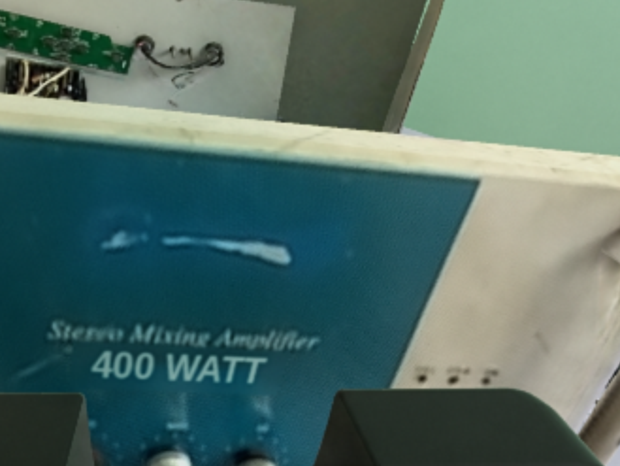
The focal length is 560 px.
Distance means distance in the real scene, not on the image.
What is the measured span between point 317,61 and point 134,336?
468 millimetres

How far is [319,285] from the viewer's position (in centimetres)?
15.5

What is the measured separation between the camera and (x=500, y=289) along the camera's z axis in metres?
0.17

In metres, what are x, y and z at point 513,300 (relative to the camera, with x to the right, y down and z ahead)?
(0.054, 0.018, 0.177)

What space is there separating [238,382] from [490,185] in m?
0.09

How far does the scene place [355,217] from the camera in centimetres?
14.7

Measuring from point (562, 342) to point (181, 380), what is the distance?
11.3cm

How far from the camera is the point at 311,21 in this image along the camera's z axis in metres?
0.56

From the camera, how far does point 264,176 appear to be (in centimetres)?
13.3

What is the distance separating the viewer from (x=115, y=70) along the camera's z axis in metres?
0.43

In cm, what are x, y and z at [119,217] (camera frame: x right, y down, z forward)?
(-4.5, -0.4, 12.7)

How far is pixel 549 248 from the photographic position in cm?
17.0

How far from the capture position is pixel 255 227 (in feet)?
0.46

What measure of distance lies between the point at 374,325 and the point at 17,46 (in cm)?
37.2

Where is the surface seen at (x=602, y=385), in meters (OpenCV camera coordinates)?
(0.087, 0.046, 0.207)

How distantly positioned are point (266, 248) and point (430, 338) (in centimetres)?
6.0

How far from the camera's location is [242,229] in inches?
5.45
